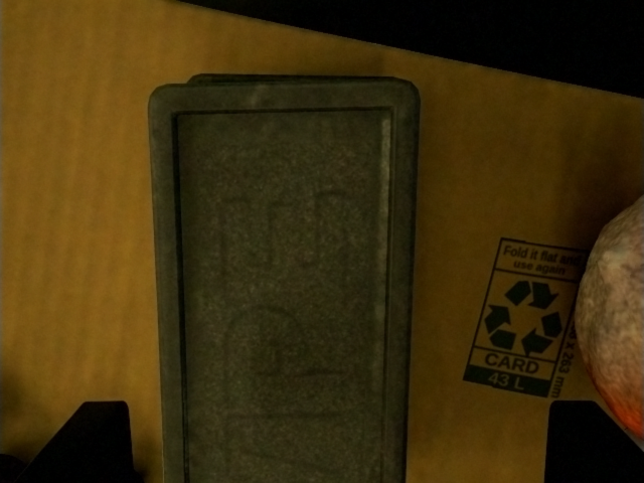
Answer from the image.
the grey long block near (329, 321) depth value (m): 0.133
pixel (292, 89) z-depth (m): 0.122
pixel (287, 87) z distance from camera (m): 0.122
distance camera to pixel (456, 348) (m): 0.220
